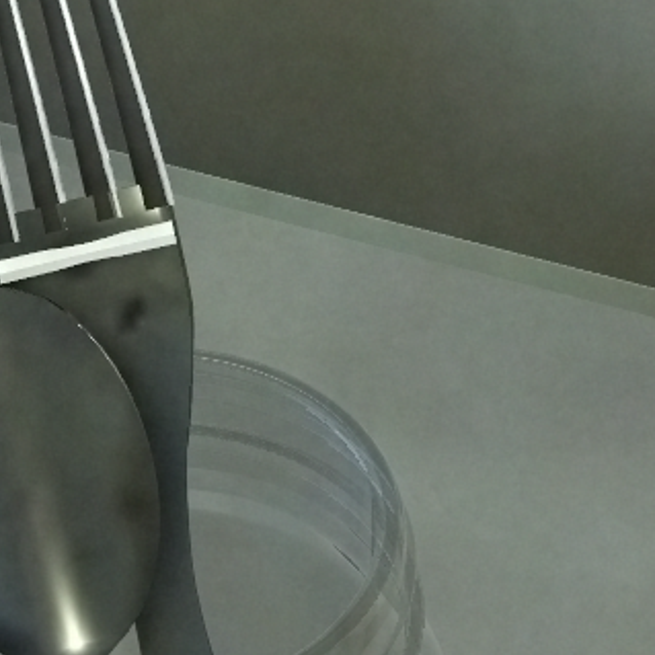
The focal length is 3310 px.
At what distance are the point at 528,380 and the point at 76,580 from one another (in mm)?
215

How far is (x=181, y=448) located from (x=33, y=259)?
3.3cm

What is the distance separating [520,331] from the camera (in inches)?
24.84

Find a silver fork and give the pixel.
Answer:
(138, 306)

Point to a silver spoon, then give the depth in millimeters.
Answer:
[42,415], 414 millimeters

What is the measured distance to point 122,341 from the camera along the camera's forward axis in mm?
414

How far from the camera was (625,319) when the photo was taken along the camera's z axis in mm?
633

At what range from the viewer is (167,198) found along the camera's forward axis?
0.41m

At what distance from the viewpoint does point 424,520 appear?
593 millimetres

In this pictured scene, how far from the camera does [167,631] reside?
0.43 meters

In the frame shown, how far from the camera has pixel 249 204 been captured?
2.169 feet

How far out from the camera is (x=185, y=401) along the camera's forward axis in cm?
42.0

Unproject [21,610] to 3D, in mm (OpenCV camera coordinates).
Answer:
(-39, 36, 416)

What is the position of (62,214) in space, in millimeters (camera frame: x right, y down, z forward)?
(-33, -14, 409)
